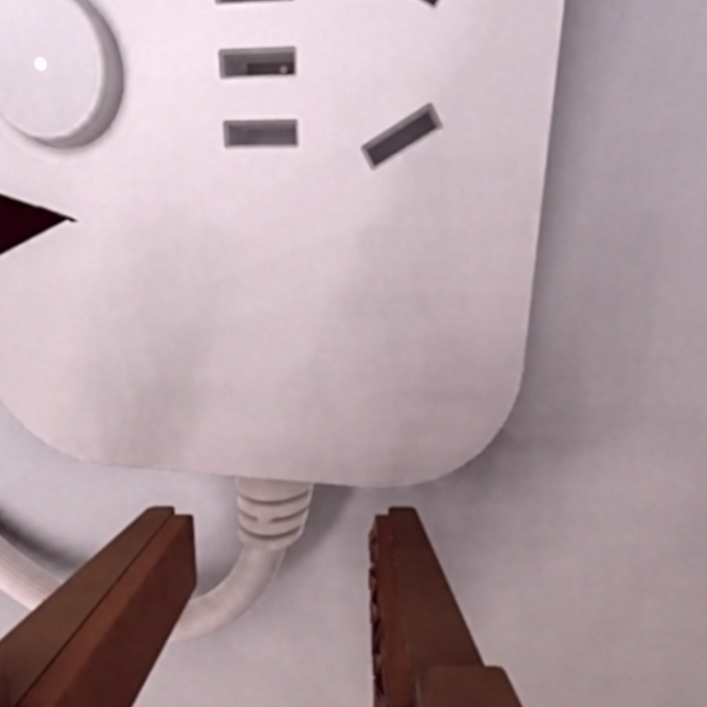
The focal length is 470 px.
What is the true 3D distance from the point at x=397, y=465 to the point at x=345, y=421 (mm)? 8
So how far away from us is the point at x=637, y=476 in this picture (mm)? 85
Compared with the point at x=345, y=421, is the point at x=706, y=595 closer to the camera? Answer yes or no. No
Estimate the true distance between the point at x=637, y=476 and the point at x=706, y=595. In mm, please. 29
